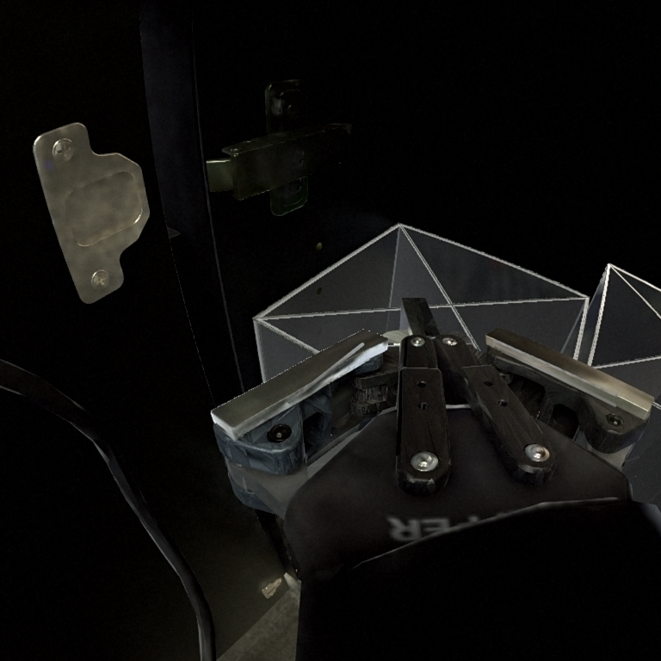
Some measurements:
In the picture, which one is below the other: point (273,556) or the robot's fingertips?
Point (273,556).

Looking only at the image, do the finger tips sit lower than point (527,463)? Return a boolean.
False.

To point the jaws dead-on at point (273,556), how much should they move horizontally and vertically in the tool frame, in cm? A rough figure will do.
11 centimetres to the left, 33 centimetres down.

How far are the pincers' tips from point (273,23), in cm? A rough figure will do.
14 centimetres.

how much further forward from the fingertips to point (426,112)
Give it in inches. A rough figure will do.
5 inches.

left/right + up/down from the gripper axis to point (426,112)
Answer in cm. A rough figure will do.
3 centimetres to the right, 10 centimetres up.

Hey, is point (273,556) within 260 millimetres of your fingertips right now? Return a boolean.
False

